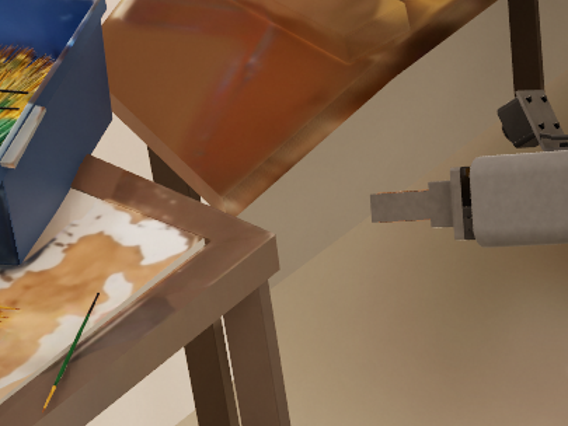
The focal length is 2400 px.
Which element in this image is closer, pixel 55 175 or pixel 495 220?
pixel 495 220

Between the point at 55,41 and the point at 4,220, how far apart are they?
0.934 ft

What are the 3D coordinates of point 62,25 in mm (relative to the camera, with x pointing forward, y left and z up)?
(2514, 232, 196)

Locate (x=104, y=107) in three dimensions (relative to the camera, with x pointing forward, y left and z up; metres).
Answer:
(2.530, 0.189, 0.111)

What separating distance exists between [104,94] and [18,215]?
0.240 metres

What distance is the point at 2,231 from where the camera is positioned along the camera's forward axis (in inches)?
91.67

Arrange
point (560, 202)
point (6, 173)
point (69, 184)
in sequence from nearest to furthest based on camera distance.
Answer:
point (560, 202) < point (6, 173) < point (69, 184)

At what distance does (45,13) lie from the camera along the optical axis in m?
2.513

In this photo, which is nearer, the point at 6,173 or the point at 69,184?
the point at 6,173

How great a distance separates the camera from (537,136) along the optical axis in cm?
125.4

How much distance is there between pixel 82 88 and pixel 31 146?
0.445ft

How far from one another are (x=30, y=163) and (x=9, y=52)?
216 millimetres

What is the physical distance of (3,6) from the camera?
2527mm

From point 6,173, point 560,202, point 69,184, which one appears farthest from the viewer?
point 69,184

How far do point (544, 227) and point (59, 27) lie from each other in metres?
1.389

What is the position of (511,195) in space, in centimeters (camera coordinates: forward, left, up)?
(120.2, -11.4, 0.9)

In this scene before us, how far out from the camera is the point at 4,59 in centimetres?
251.5

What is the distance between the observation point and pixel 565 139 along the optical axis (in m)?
1.241

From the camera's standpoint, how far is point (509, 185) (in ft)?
3.943

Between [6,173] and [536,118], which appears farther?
[6,173]

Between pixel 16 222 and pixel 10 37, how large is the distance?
0.293 metres

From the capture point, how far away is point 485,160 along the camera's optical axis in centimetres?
121.4

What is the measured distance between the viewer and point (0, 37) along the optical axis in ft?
8.368
